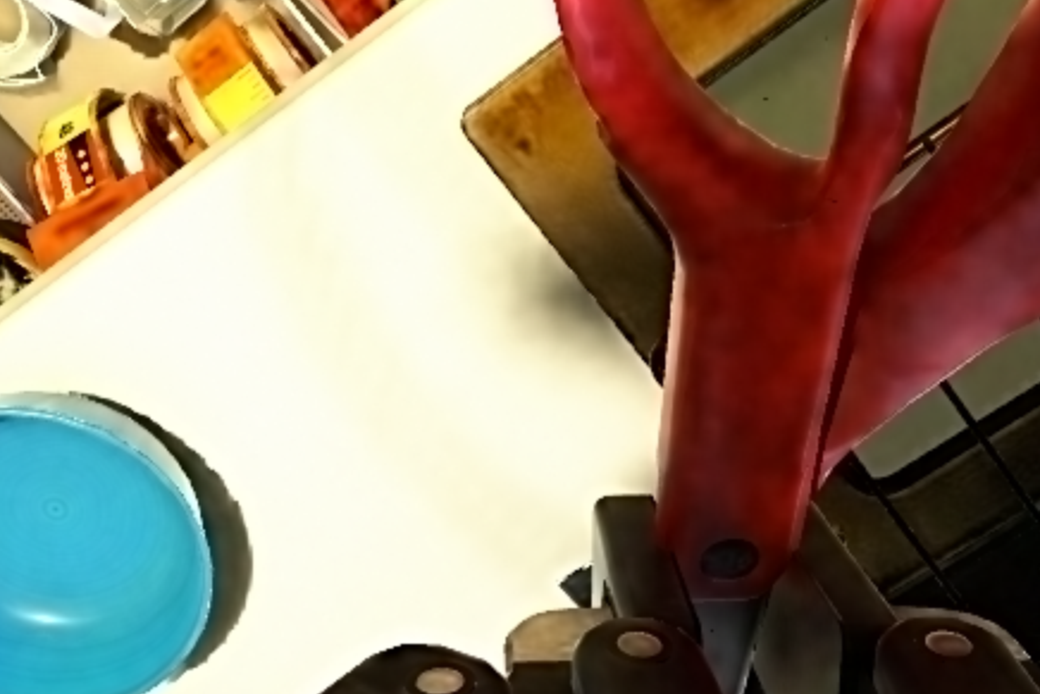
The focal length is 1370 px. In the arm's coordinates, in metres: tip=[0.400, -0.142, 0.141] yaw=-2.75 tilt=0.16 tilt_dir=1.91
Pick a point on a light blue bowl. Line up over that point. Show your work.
Light blue bowl: at (8, 592)
Spot straight below the gripper: (561, 121)
Offset right in the picture ≈ -0.186 m
Offset up in the picture ≈ -0.187 m
Picture right, in the arm's axes = (cos(yaw), sin(yaw)) = (cos(-2.75), sin(-2.75)) = (-0.924, -0.382)
Picture up, in the arm's axes = (-sin(yaw), cos(yaw)) = (0.382, -0.924)
Move = offset right · picture right + offset up · picture up = -0.186 · (-0.924, -0.382) + (-0.187) · (0.382, -0.924) = (0.100, 0.244) m
Goal = tip + move = (0.400, -0.142) + (0.100, 0.244) = (0.500, 0.102) m
Distance to move = √(0.100² + 0.244²) = 0.264 m
Lined up to begin with (within 0.02 m)? 0.264 ≥ 0.02, so no
